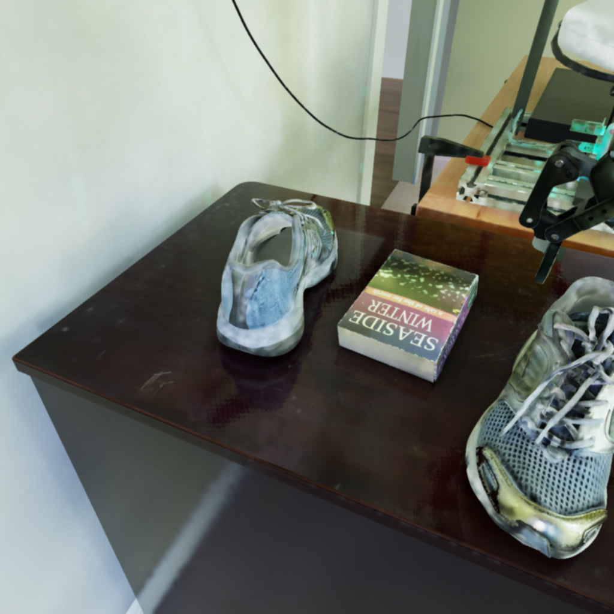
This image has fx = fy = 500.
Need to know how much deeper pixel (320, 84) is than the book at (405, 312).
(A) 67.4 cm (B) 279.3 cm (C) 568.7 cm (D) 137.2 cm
(A)
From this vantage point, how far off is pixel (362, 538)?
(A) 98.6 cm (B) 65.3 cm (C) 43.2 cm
(C)
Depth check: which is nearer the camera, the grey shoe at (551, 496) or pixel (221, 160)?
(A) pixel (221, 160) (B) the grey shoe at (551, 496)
(B)
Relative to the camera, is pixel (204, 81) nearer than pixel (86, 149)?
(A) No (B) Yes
(A)
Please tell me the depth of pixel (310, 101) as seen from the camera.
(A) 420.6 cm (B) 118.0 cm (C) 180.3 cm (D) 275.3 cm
(B)
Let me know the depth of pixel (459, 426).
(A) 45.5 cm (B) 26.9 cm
(A)
